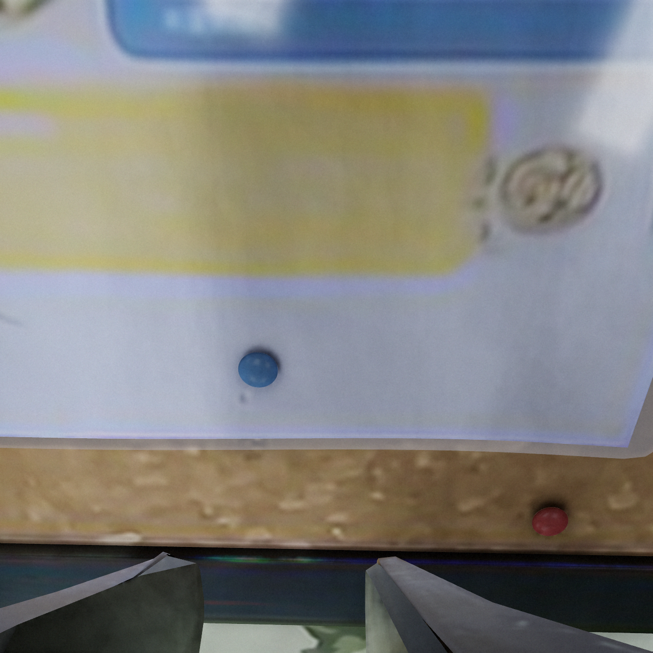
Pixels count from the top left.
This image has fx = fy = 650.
the spot at pixel (399, 285) vs the red thumbtack at (540, 522), which is further away
Answer in JSON.
=> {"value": "red thumbtack at (540, 522)"}
Farther one, the spot at pixel (574, 171) or the spot at pixel (414, 452)? Answer in JSON.
=> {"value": "spot at pixel (414, 452)"}
How much distance separates the camera from the blue thumbtack at (257, 368)? In metres, please. Answer in JSON.
=> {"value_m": 0.160}
Tell me: the spot at pixel (397, 143) or the spot at pixel (287, 520), which is nearer the camera? Answer in JSON.
=> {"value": "spot at pixel (397, 143)"}
distance camera the spot at pixel (429, 156)
In metres, please. Answer in JSON.
=> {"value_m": 0.140}
